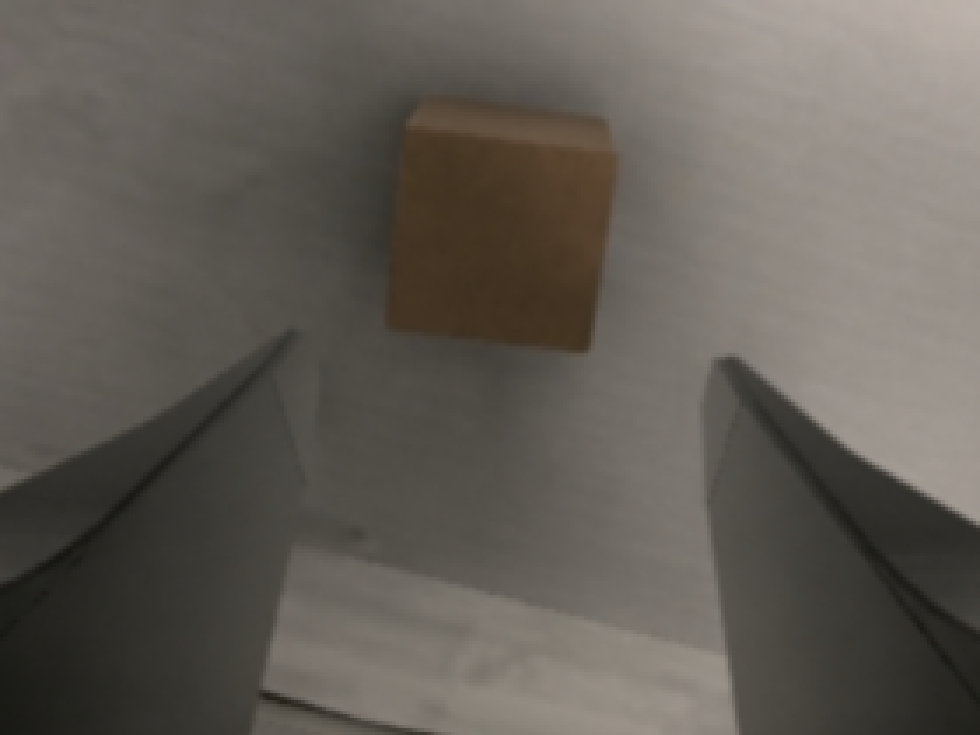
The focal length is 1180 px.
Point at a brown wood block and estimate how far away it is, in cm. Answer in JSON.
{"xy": [530, 236], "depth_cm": 15.9}
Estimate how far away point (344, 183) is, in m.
0.187
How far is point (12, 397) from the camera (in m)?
0.196
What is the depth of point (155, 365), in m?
0.195
